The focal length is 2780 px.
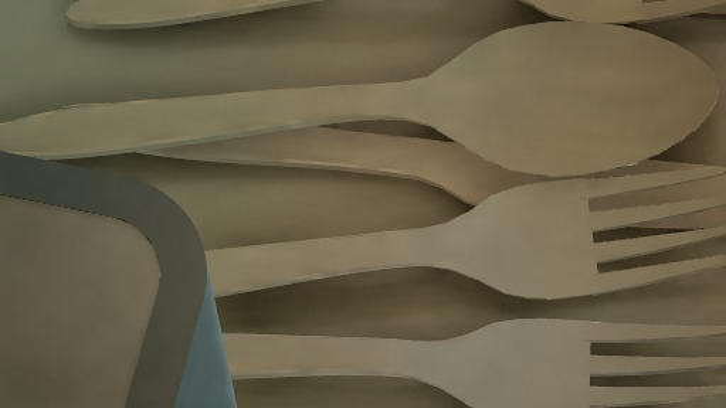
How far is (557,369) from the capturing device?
551 millimetres

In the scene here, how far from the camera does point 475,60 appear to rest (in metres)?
0.571

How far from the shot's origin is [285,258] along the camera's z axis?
553mm

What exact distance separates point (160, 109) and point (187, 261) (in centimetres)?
32.1

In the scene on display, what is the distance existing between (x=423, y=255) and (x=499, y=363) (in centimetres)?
2.6

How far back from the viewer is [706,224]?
1.847 ft

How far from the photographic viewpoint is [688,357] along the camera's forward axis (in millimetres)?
547

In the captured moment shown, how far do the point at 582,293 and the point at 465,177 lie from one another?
35 millimetres

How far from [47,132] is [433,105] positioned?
80 mm

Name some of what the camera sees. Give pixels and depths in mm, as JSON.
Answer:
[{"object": "beige spoon", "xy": [522, 99], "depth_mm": 574}, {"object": "beige fork", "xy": [489, 376], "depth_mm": 548}]

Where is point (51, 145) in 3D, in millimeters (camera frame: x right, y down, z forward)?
(-64, -12, 571)

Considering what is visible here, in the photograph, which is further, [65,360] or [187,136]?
[187,136]

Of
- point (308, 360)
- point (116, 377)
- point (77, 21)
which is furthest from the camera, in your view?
point (77, 21)

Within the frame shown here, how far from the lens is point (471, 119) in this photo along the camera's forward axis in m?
0.569

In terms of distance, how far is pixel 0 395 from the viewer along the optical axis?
246 millimetres

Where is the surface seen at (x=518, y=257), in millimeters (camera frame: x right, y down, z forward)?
(31, 11, 559)

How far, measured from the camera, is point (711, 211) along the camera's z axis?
22.20 inches

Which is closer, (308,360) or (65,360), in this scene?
(65,360)
